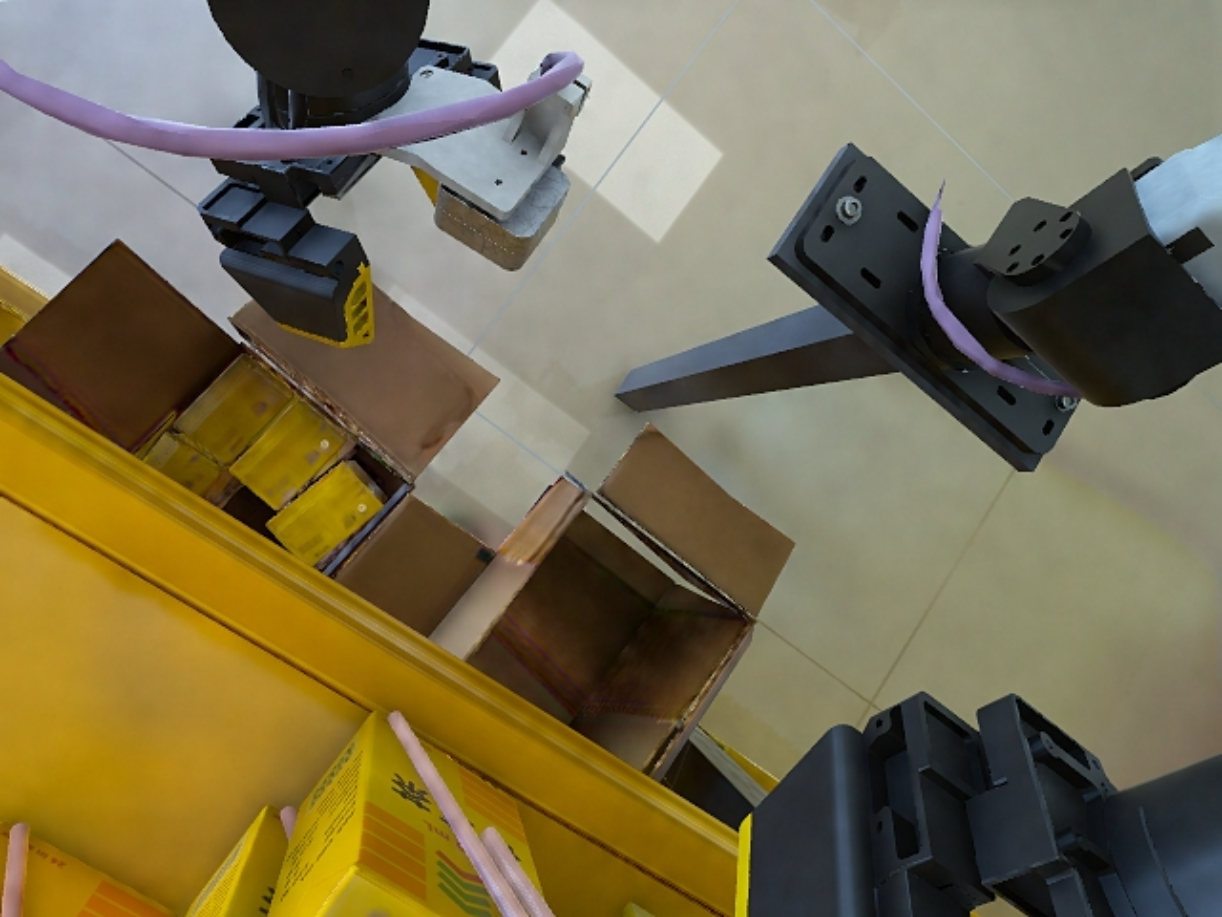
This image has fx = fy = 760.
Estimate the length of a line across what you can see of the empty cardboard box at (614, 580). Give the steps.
Real span ≈ 17.9 cm
Edges: (522, 519), (738, 661)
Span in the image = √((738 - 522)² + (661 - 519)²) = 258 px
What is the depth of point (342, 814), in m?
0.20
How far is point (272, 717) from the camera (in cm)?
25.9
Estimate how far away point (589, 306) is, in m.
1.05
